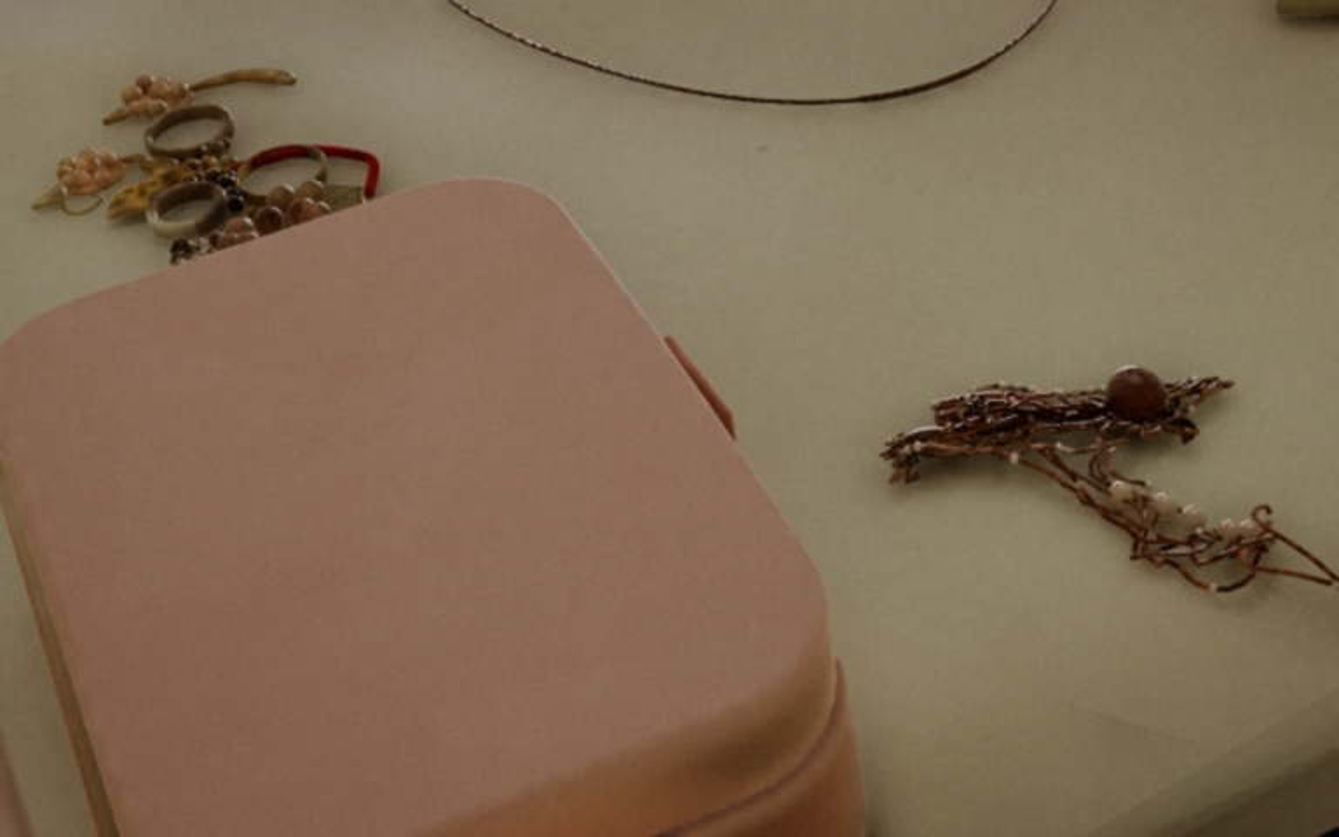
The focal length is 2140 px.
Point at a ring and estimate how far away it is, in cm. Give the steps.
Position in the image: (187, 232)
Endpoints: (148, 220), (226, 203)
Span in pixels = sqrt((226 - 148)**2 + (220 - 203)**2) = 80 px
Physical span ~ 1.9 cm
Distance = focal length * physical span / span in pixels = 2140 * 1.9 / 80 = 50.8 cm
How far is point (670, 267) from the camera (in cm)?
47.3
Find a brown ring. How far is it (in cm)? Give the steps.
Position in the image: (164, 121)
Endpoints: (146, 147), (233, 120)
Span in pixels = sqrt((233 - 146)**2 + (147 - 120)**2) = 91 px
Physical span ~ 2.2 cm
Distance = focal length * physical span / span in pixels = 2140 * 2.2 / 91 = 51.7 cm
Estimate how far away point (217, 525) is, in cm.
34.4
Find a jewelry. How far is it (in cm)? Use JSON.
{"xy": [349, 196], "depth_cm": 50.6}
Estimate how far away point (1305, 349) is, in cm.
42.4
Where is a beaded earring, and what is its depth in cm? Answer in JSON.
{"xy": [91, 173], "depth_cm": 53.1}
